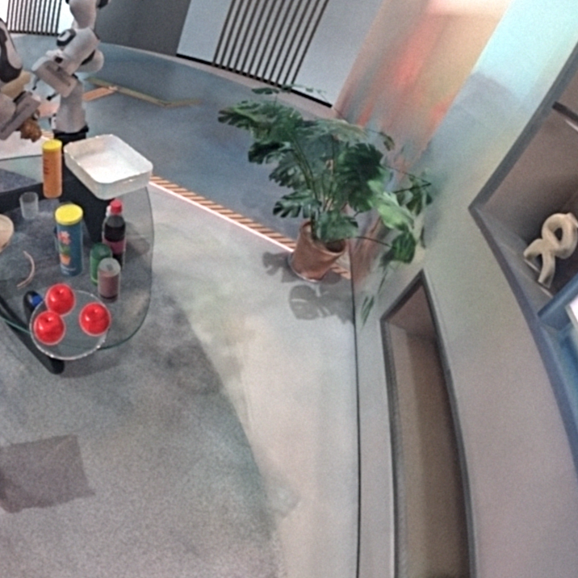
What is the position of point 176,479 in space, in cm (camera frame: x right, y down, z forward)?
(-34.3, 59.2, 95.4)

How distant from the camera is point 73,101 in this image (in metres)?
1.208

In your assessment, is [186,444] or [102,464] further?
[186,444]

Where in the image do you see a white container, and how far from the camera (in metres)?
(110,172), 1.215 metres

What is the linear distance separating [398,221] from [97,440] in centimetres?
127.5

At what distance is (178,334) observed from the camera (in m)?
1.319

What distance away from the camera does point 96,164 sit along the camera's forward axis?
4.005 ft

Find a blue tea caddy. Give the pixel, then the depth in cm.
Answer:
[68, 250], 77.8 cm

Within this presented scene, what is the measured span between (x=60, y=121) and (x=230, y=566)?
1867 mm

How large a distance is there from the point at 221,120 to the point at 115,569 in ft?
5.488

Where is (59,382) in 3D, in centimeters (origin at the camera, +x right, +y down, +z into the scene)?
(-77.0, 31.3, 99.0)

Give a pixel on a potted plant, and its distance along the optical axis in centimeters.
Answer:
[270,132], 152.7 centimeters

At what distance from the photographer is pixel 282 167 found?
5.483 feet

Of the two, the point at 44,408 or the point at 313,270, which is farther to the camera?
the point at 313,270

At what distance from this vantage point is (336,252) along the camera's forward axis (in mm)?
1754

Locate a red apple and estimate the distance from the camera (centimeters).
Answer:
(98, 313), 73.3 centimeters

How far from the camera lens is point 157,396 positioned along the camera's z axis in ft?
3.664

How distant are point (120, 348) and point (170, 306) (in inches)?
11.41

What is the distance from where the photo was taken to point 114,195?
3.670ft

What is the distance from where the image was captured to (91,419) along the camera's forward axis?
3.158 feet

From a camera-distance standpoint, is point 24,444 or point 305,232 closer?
point 24,444
